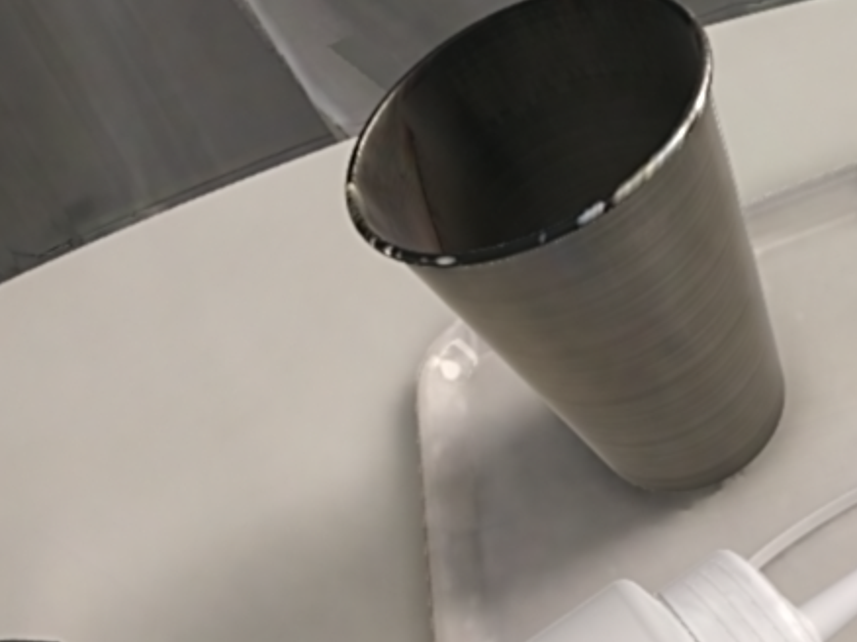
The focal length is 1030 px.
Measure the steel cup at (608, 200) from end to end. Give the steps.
Physical size ~ 12.1 cm
Endpoints: (439, 45), (780, 358)
Size in pixels = sqrt((780 - 439)**2 + (358 - 45)**2) = 463 px
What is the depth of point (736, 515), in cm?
28.5
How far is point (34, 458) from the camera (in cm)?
45.4
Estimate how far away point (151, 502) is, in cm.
39.9
